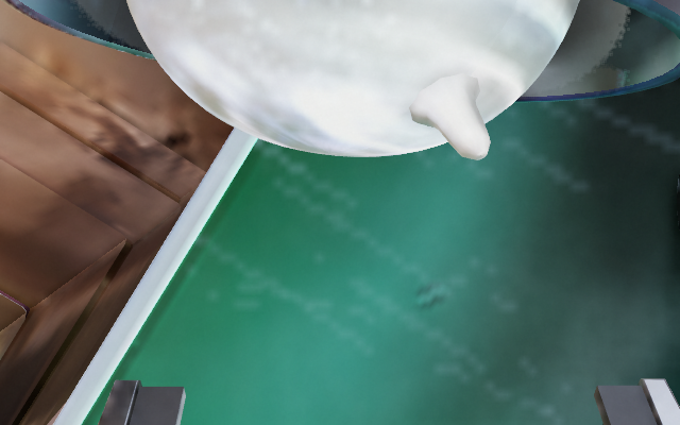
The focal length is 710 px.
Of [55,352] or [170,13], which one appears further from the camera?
[55,352]

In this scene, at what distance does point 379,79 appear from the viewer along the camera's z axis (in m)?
0.117

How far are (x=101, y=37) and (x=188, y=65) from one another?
0.051m

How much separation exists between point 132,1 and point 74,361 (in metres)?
0.714

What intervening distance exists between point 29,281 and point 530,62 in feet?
1.355

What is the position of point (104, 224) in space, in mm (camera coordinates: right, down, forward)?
(-205, 11, 620)

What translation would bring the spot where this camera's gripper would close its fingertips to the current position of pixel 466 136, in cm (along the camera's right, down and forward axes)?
(1.2, -4.3, -1.8)

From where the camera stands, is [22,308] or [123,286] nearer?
[22,308]

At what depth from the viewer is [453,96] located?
12.0cm

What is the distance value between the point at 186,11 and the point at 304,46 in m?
0.022

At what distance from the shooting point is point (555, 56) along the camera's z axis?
0.173 meters

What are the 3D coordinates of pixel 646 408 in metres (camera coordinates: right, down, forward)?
(0.051, 0.032, 0.118)

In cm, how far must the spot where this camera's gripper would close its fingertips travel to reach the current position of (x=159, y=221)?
62.8

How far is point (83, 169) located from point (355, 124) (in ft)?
2.167

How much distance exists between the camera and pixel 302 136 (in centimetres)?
13.6

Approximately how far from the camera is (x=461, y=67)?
11.9 cm

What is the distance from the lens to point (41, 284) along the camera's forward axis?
466 millimetres

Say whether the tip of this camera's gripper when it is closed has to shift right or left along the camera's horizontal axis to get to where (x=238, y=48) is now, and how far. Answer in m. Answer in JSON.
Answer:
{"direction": "left", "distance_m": 0.025}

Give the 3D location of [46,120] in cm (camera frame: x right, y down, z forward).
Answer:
(-33.3, -10.4, 80.4)

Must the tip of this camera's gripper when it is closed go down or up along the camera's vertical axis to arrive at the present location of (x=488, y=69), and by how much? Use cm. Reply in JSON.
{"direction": "up", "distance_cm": 5.5}

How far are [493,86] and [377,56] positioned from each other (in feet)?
0.083

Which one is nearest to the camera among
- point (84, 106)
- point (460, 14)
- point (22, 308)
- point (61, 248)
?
point (460, 14)

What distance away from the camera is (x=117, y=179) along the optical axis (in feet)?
2.523

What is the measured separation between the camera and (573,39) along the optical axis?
0.167 meters

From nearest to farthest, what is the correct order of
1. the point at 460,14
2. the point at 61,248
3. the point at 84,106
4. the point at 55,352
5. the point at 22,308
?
the point at 460,14 → the point at 22,308 → the point at 61,248 → the point at 55,352 → the point at 84,106

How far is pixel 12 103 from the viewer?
786 millimetres

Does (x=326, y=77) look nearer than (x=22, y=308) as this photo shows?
Yes
